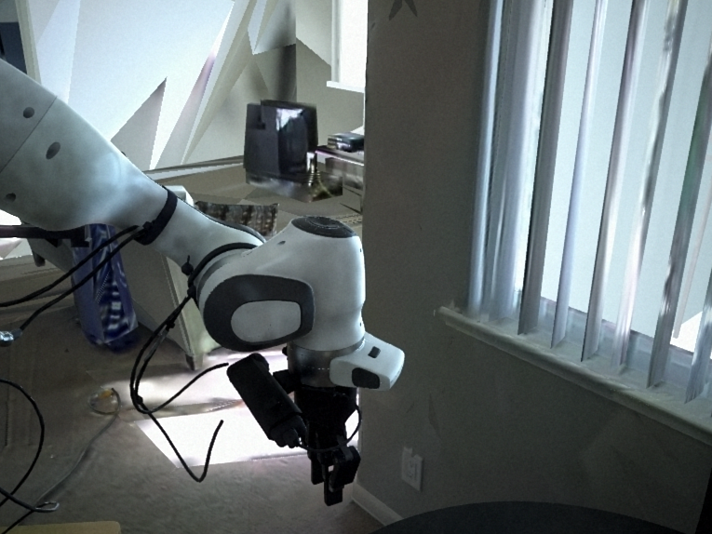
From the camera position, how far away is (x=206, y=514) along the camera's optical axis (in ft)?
7.50

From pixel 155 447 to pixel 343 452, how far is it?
6.757ft

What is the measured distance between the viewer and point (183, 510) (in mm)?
2305

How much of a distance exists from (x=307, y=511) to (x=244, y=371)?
67.11 inches

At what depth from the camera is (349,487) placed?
95.42 inches

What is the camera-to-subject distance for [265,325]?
0.68 metres

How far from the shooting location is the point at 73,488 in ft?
7.85

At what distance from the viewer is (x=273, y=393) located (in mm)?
721

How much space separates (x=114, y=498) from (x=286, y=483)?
1.957 ft

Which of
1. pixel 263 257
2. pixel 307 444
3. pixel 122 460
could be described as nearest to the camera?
pixel 263 257

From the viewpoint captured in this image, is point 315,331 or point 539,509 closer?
point 315,331

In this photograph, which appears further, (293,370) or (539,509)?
(539,509)

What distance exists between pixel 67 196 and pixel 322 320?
0.903 feet

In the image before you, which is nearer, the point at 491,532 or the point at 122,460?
the point at 491,532

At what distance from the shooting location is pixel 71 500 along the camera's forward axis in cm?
234.1

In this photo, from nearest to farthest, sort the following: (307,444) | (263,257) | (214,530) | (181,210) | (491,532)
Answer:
(263,257)
(181,210)
(307,444)
(491,532)
(214,530)

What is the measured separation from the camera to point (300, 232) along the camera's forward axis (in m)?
0.69

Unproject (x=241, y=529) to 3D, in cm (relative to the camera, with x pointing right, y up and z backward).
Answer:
(-37.7, -86.5, -222.6)

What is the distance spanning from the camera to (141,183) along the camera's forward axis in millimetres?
692

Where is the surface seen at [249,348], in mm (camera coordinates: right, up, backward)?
(-108, -83, -686)

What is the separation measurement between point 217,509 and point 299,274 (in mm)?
1869

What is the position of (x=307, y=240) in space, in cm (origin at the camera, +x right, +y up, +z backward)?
(-4.9, 2.7, -68.1)

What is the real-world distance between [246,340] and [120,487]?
2.00 m
